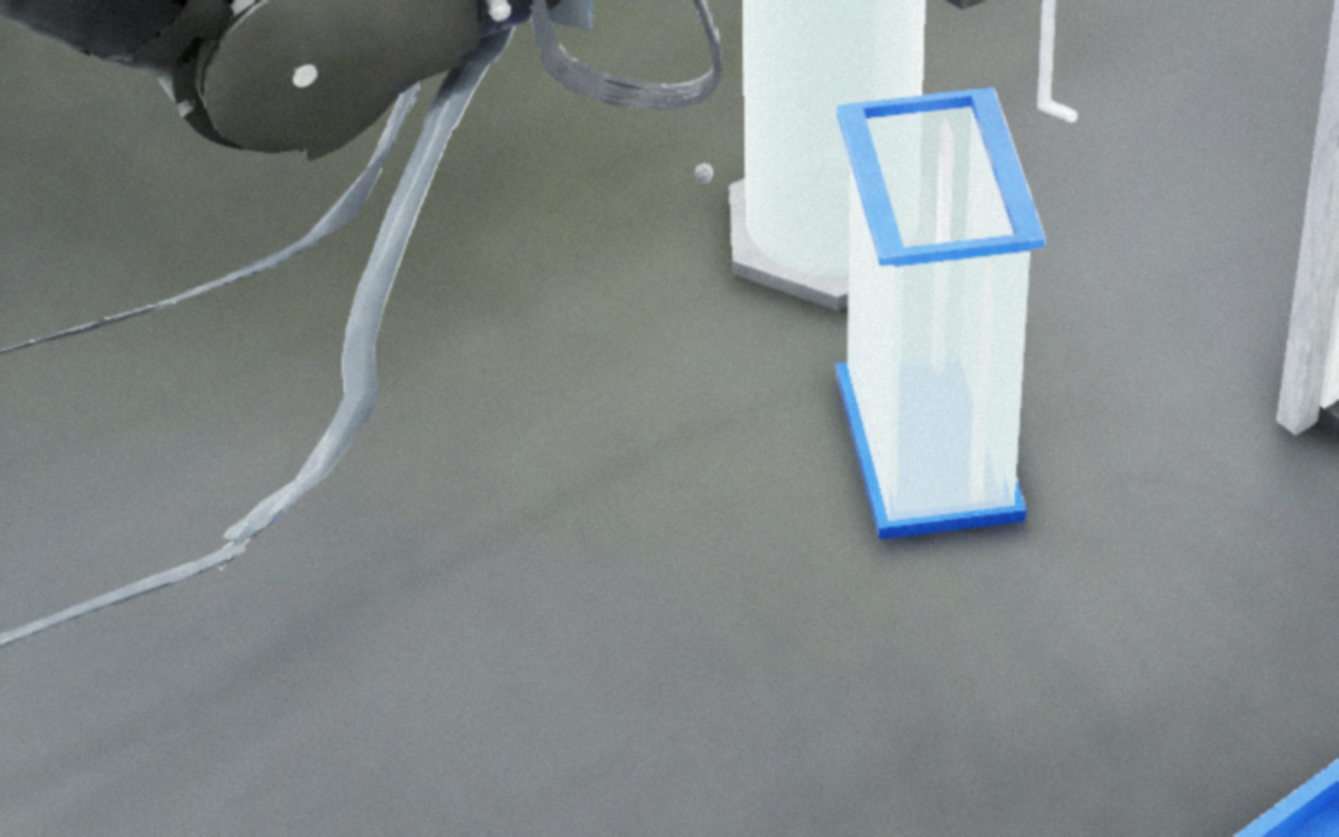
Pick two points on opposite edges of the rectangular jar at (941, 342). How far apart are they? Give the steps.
Physical size ~ 12.2 cm
Endpoints: (941, 92), (941, 531)
Apparent size = 531 - 92 = 439 px
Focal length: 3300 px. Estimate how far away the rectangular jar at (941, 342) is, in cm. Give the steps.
Depth = focal length * physical size / apparent size = 3300 * 12.2 / 439 = 91.7 cm
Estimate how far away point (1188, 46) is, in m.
1.08
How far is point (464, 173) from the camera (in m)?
1.04
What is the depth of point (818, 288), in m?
0.99
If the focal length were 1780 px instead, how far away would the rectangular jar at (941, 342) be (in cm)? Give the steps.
Depth = focal length * physical size / apparent size = 1780 * 12.2 / 439 = 49.5 cm
